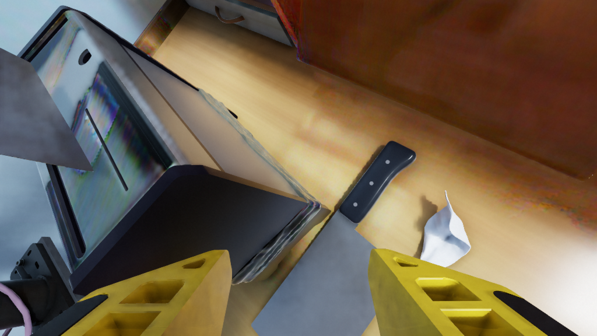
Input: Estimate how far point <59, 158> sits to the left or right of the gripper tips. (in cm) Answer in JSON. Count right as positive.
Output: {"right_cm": -9.2}
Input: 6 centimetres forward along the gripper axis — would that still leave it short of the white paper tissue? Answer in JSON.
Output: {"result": true}
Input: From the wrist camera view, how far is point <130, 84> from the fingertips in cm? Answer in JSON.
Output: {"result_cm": 14.2}
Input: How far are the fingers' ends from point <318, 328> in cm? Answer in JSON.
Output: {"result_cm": 22.2}
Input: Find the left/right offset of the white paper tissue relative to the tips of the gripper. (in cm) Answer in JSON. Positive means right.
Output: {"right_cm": 14.5}
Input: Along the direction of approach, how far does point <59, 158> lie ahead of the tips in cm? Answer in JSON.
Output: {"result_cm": 2.4}
